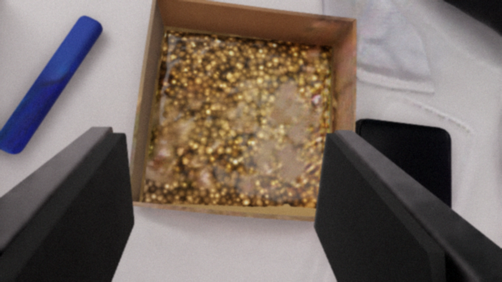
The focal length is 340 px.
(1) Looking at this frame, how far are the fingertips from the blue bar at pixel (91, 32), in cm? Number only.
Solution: 23.2
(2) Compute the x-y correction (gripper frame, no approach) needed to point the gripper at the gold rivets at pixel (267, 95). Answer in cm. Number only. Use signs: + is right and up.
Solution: (3.5, -2.8)
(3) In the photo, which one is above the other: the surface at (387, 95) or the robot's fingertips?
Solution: the surface at (387, 95)
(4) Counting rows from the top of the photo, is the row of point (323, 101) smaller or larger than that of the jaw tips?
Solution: smaller
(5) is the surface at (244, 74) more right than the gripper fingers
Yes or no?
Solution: yes
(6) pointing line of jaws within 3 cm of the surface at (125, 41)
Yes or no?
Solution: no
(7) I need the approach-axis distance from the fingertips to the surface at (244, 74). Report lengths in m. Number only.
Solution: 0.197
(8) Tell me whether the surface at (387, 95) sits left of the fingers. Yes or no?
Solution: no
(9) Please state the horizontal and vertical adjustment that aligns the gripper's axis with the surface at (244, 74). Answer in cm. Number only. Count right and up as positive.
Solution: (1.7, -1.3)
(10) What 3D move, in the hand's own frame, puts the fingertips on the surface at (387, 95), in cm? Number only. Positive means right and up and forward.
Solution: (13.7, -3.2, 19.7)
